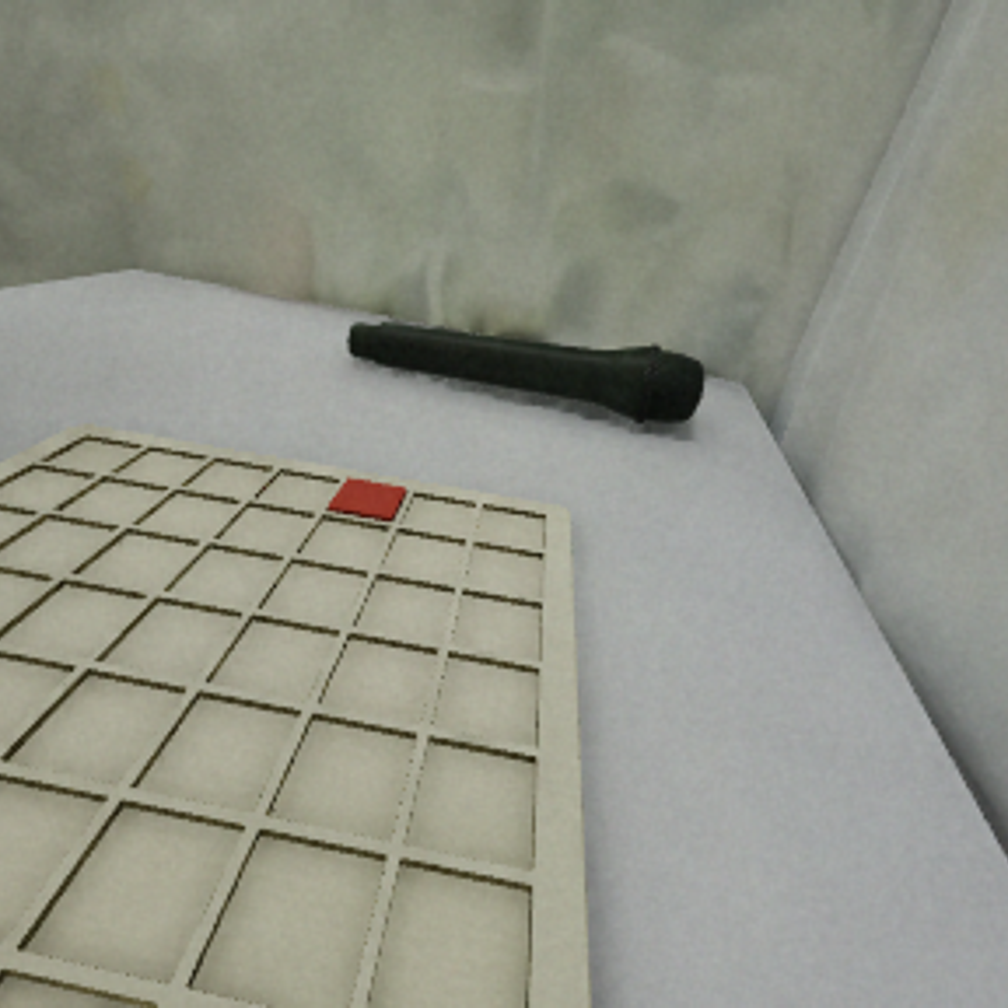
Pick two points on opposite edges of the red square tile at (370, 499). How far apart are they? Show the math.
Real span ~ 2.7 cm
Opposite edges: (336, 494), (402, 505)
Span in the image = sqrt((402 - 336)**2 + (505 - 494)**2) = 67 px
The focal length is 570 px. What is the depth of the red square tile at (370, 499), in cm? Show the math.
Depth = focal length * real span / span in the image = 570 * 2.7 / 67 = 23.0 cm
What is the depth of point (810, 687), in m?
0.182
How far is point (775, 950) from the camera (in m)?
0.116
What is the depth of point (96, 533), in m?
0.197
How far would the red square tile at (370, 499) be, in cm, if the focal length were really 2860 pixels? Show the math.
Depth = focal length * real span / span in the image = 2860 * 2.7 / 67 = 115.3 cm
